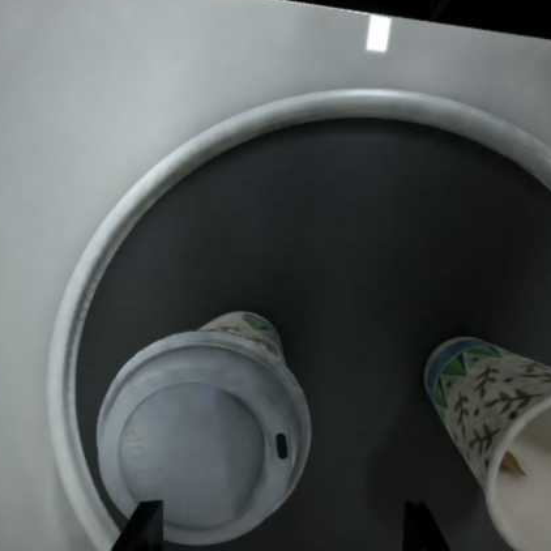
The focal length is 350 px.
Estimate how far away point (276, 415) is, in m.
0.134
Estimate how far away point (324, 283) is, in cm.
25.4
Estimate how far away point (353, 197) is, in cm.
24.7
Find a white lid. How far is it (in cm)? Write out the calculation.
Location: (221, 451)
Endpoints: (203, 330), (203, 544)
Apparent size = 544 - 330 = 214 px
Actual size ≈ 8.5 cm
Depth = focal length · actual size / apparent size = 350 · 8.5 / 214 = 13.9 cm
